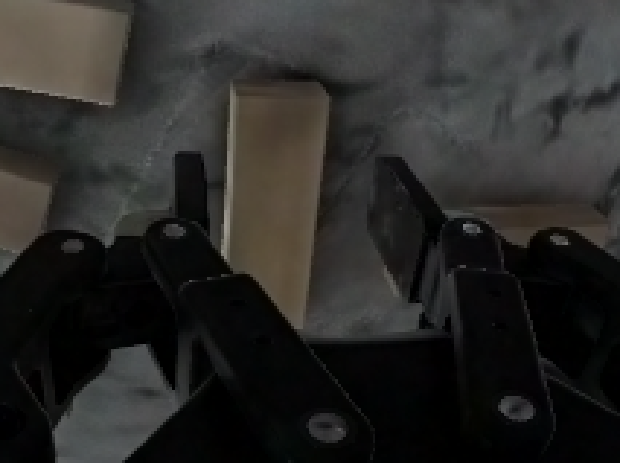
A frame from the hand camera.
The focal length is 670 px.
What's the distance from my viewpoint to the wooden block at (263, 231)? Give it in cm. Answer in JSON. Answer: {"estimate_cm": 18.8}
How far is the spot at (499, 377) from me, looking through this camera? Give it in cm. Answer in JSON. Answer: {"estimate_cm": 8.8}
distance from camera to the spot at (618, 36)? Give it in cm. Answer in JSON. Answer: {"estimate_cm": 19.8}
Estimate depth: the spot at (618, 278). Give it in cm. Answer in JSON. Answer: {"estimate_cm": 12.1}
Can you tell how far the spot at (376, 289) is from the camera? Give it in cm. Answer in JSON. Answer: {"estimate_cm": 22.6}
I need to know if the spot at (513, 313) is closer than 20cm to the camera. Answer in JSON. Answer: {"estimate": true}
